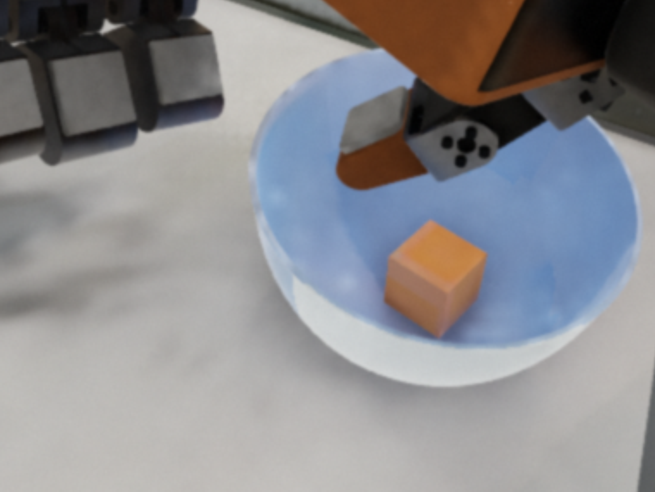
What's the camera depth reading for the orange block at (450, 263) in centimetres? 37.9 centimeters.
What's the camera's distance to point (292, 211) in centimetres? 39.5 centimeters.
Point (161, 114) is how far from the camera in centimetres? 31.7 centimeters.
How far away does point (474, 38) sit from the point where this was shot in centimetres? 13.6 centimeters.
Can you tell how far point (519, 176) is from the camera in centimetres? 41.4 centimeters.
